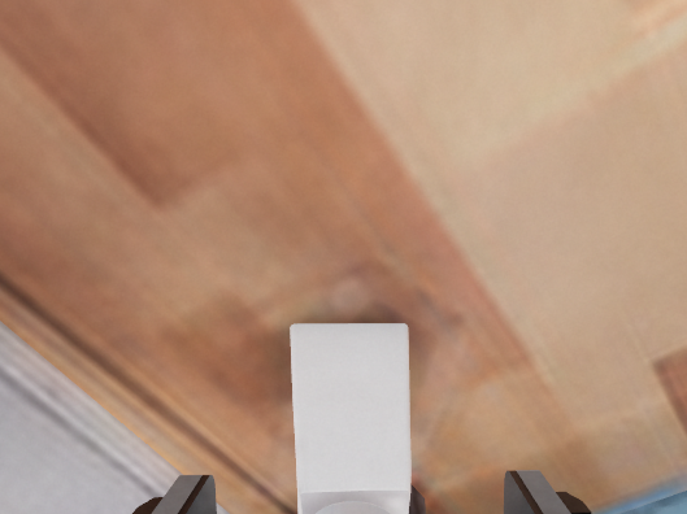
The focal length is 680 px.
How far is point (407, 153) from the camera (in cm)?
16.6
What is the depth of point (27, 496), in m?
0.18
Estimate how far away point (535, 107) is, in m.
0.16
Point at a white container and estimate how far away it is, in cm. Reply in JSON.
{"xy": [353, 369], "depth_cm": 18.4}
